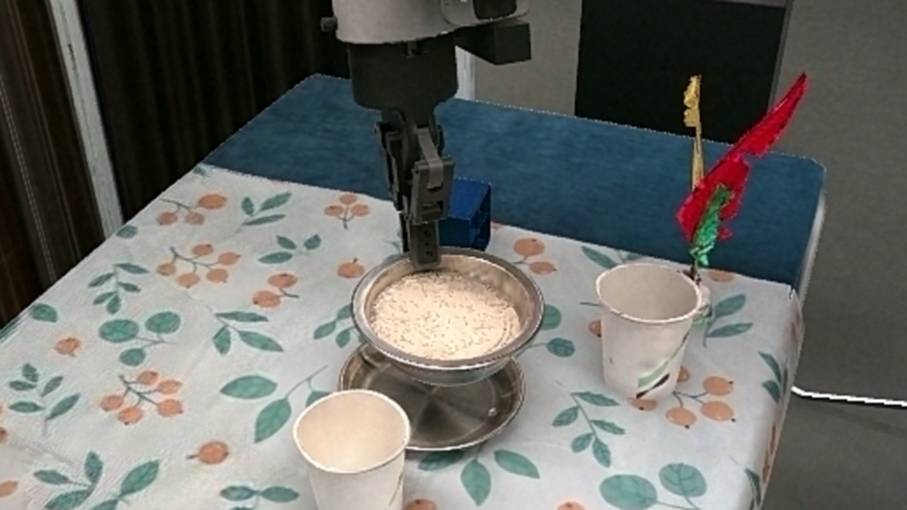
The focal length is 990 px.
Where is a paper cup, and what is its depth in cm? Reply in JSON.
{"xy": [343, 437], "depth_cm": 66.0}
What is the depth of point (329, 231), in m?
0.947
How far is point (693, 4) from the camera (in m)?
2.161
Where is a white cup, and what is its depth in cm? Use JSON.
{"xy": [651, 331], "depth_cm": 68.9}
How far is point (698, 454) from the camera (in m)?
0.683
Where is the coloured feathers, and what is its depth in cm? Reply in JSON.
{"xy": [698, 220], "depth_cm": 76.9}
